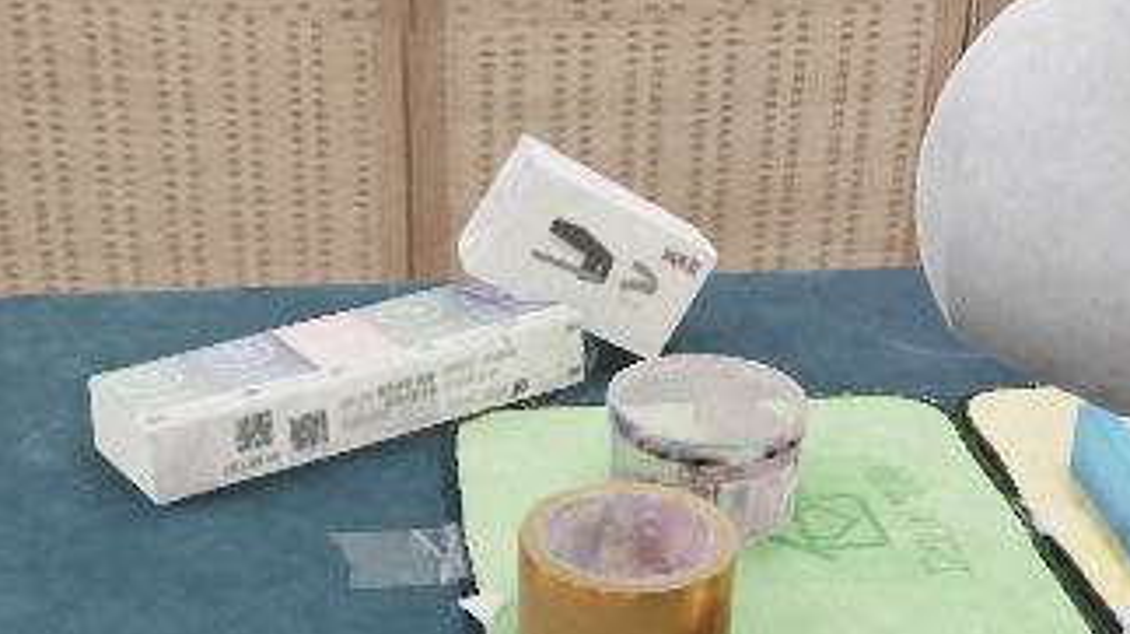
estimated width of the white stapler box at pixel [554, 215] (mm): 78
longest side of the long rectangular box at pixel [257, 401] (mm): 283
the white stapler box at pixel [554, 215] real-world length (mm): 137
